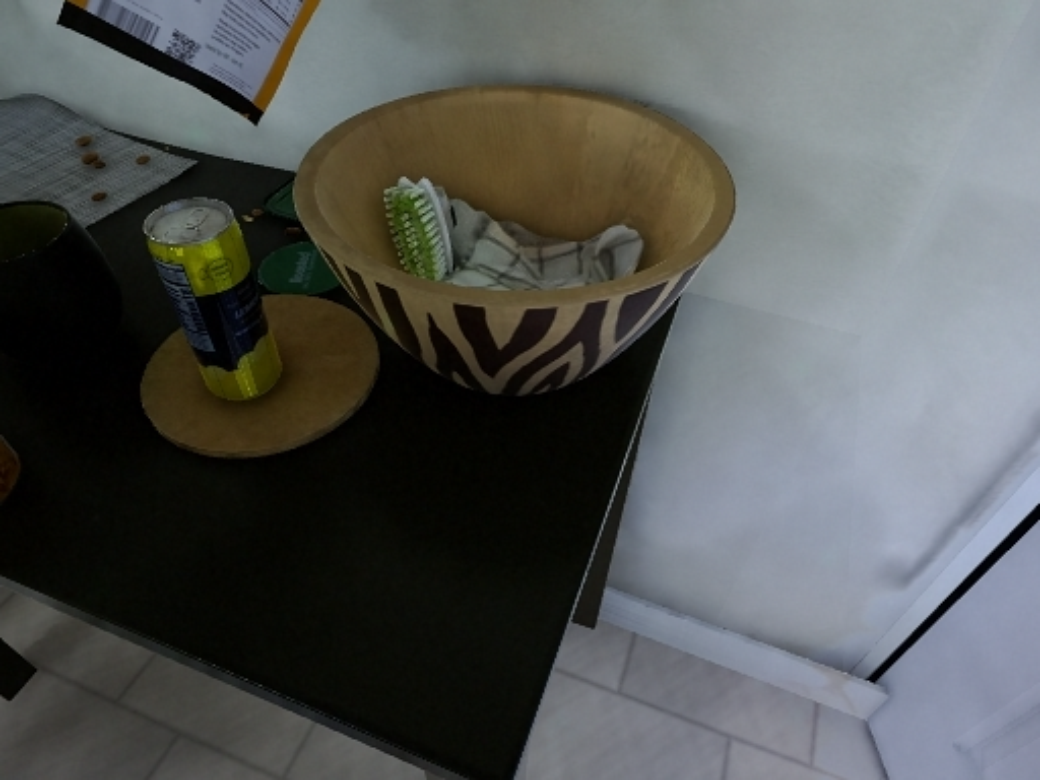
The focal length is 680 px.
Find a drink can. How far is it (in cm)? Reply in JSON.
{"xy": [210, 234], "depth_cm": 43.1}
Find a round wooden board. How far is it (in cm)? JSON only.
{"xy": [346, 350], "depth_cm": 56.3}
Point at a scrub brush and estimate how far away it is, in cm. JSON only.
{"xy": [431, 230], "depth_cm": 55.0}
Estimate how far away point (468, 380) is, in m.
0.49
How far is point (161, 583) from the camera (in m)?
0.42
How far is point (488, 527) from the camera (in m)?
0.46
